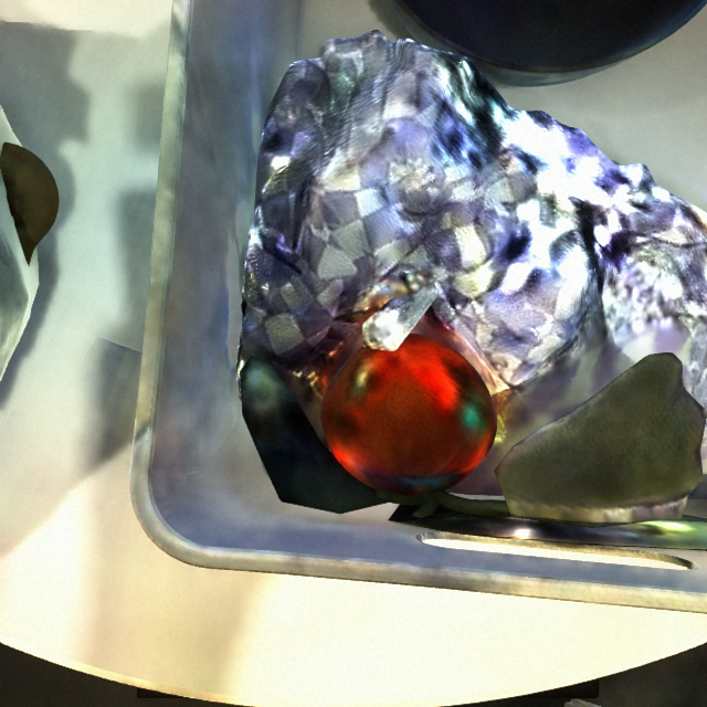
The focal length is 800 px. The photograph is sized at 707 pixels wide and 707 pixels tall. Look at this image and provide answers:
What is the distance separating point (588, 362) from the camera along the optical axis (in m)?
0.346

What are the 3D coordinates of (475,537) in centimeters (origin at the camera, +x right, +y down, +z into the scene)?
(4.8, 7.3, 31.7)

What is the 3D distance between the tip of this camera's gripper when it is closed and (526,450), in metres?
0.156

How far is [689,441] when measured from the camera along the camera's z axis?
293 mm

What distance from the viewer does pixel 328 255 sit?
32.9cm

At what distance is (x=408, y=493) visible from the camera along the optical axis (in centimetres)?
31.9

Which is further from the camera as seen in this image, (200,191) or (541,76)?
(541,76)

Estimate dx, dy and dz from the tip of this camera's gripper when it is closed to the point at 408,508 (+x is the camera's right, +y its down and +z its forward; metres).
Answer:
(0.020, -0.007, 0.176)

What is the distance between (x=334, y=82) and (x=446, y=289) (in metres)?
0.118

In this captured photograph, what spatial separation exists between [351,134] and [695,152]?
0.633ft

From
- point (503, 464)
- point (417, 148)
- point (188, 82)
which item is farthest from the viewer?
point (417, 148)

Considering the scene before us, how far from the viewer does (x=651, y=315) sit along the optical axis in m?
0.358

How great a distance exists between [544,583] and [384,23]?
0.307 m

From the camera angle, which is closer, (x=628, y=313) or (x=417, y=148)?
(x=417, y=148)

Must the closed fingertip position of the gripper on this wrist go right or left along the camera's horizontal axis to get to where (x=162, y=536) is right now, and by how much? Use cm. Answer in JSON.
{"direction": "left", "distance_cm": 6.4}

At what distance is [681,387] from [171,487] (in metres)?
0.183

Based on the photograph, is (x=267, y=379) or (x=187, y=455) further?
(x=267, y=379)

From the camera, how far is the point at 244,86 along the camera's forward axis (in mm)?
342

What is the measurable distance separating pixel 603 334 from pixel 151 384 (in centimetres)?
19.6

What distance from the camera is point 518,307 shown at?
1.080ft

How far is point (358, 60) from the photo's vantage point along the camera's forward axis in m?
0.378

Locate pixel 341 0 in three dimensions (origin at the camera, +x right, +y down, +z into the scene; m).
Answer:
(-0.006, -0.189, 0.429)

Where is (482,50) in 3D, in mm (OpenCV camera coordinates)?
(67, -157, 417)

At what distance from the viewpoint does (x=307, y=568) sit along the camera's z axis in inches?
10.09

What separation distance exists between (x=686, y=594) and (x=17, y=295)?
0.286m

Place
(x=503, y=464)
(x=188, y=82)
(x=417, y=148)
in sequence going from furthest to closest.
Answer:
(x=417, y=148)
(x=503, y=464)
(x=188, y=82)
